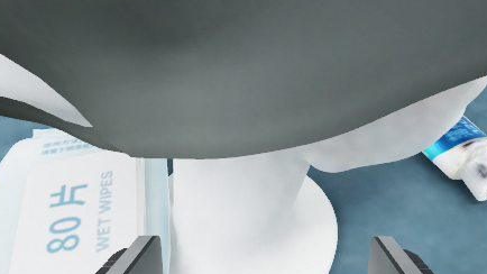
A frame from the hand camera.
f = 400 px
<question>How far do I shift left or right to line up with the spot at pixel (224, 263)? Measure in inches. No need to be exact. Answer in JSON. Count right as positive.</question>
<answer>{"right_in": -1}</answer>
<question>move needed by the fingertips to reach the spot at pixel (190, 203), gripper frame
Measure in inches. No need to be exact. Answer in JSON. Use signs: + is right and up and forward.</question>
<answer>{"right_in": -1, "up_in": 0, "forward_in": 2}</answer>
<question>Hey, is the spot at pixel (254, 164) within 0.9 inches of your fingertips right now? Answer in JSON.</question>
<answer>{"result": false}</answer>
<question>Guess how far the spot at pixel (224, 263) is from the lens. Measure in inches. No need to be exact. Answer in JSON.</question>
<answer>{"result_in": 9}</answer>
